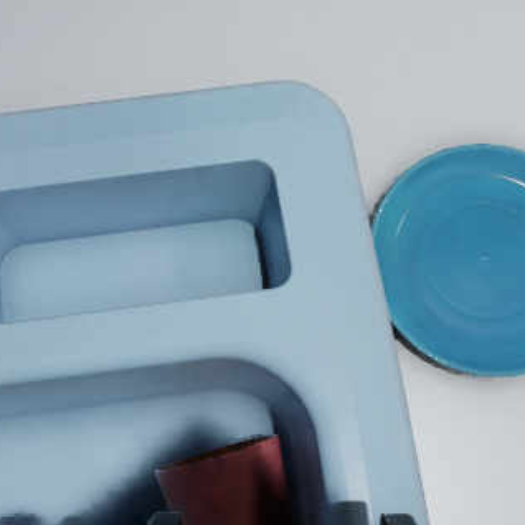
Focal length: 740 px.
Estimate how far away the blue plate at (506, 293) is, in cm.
30.9
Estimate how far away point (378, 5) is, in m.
0.340
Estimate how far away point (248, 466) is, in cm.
22.0
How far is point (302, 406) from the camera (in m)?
0.209
